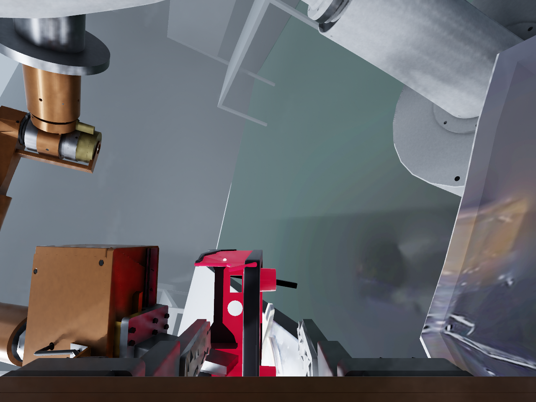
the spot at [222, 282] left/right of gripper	left
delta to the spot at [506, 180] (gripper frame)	right 25.0 cm, up 10.2 cm and forward 13.5 cm
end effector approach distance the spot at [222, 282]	9.4 cm
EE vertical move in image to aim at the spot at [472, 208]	up
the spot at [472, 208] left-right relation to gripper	right
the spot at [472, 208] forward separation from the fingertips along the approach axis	13.0 cm
